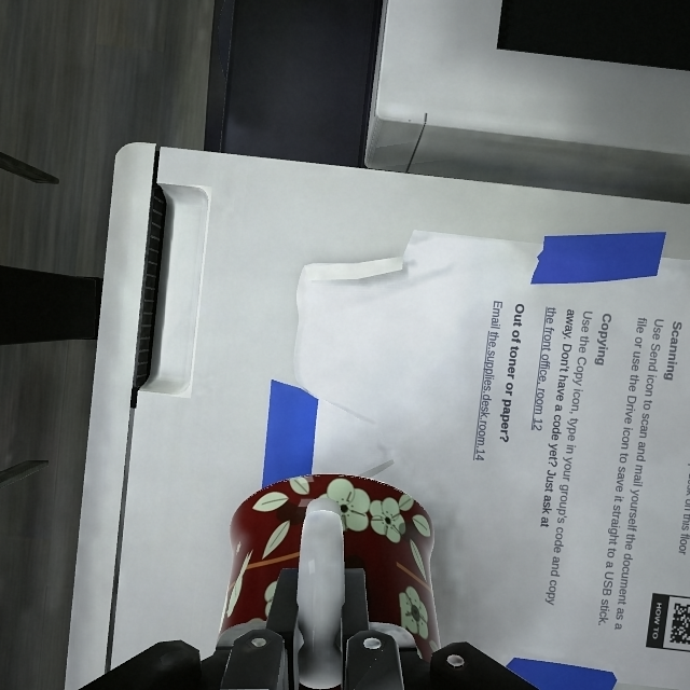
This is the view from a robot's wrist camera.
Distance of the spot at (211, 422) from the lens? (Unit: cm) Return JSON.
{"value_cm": 28.5}
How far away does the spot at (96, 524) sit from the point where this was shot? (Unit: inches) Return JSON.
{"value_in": 11.4}
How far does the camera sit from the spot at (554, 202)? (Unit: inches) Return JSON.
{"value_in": 11.0}
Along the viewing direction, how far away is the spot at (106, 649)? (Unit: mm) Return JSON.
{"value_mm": 290}
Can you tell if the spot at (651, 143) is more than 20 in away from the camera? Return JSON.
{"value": false}
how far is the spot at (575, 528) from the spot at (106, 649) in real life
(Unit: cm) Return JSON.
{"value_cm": 24.6}
